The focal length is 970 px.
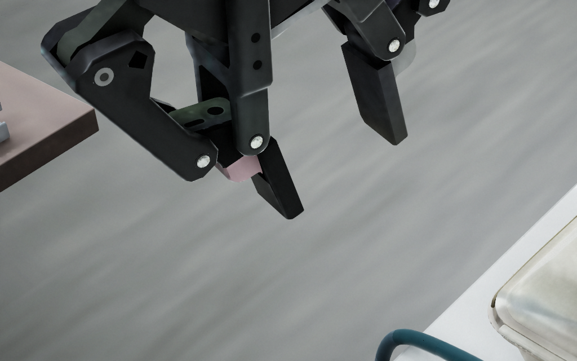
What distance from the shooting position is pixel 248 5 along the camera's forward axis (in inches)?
10.66

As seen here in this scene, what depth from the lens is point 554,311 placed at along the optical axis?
471 millimetres

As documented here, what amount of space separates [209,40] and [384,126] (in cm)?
8.7

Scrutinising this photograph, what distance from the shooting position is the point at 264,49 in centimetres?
28.2

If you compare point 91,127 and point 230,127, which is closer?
point 230,127

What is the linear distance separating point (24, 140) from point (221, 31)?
46.7 centimetres

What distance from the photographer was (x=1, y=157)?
70.0cm

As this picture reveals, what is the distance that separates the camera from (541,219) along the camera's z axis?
2.014 feet

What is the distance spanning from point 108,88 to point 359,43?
99 mm

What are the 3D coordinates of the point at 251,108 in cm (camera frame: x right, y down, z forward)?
(-1.1, -2.2, 29.6)

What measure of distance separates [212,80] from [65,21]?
5.5cm

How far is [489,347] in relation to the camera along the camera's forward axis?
1.752 ft

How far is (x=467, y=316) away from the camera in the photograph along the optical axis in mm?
553

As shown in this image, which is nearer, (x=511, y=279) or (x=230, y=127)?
(x=230, y=127)

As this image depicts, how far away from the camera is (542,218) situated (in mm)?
615

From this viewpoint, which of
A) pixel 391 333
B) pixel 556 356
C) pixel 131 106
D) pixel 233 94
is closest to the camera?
pixel 131 106

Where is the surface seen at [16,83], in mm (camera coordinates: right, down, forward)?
(-217, -77, 777)

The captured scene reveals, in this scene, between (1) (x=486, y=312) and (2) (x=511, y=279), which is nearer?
(2) (x=511, y=279)

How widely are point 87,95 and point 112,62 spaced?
11 millimetres

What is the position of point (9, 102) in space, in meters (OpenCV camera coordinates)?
(-0.216, -0.060, 0.755)

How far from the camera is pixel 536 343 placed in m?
0.473

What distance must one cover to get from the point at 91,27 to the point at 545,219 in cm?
41.5

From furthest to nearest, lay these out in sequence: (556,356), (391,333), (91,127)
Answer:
(91,127)
(391,333)
(556,356)
